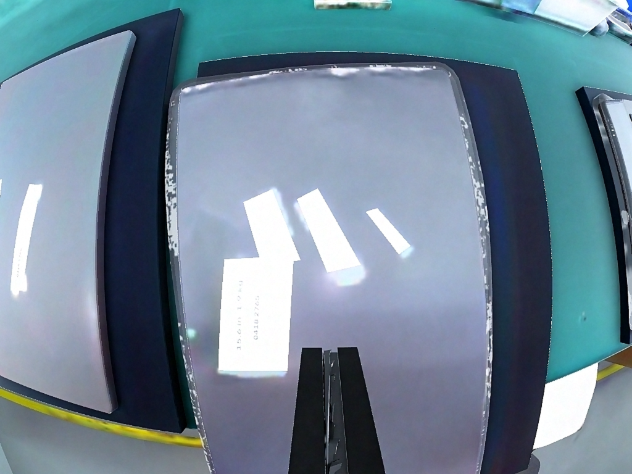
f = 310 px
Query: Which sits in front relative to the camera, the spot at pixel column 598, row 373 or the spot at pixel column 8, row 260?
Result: The closer one is the spot at pixel column 8, row 260.
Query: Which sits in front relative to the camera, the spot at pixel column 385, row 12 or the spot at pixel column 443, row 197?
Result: The closer one is the spot at pixel column 443, row 197.
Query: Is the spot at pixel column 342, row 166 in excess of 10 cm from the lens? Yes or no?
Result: Yes
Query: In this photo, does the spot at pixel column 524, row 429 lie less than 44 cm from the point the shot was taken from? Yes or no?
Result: Yes
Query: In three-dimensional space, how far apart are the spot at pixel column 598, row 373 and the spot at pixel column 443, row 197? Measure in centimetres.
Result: About 158.7 cm apart.
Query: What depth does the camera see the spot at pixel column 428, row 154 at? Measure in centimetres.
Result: I'd estimate 21.3 cm.
